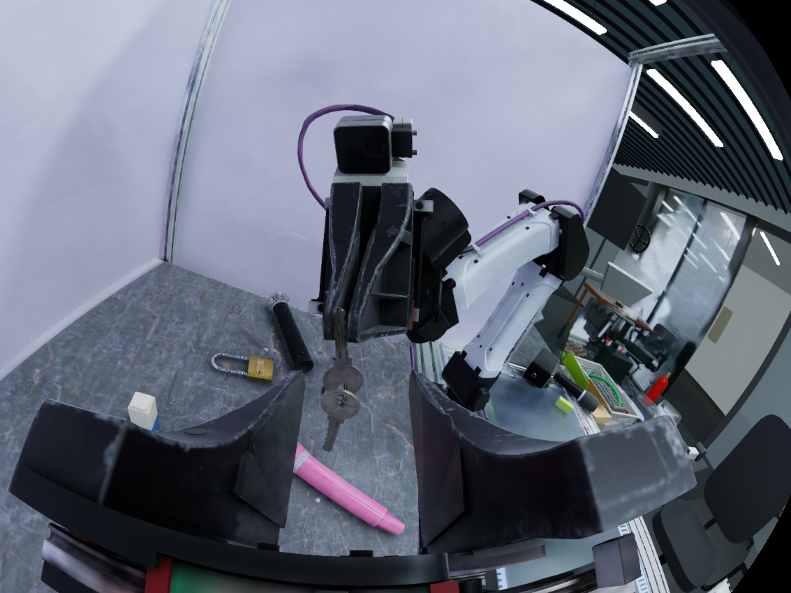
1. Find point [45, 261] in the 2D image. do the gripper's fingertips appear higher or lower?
Lower.
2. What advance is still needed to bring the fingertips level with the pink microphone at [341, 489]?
0.9 inches.
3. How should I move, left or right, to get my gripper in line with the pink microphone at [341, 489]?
Left.
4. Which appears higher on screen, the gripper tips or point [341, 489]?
The gripper tips.
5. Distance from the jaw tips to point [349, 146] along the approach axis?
6.3 inches.
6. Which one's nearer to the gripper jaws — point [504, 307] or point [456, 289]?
Point [456, 289].
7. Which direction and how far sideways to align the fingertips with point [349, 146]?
0.3 inches left.
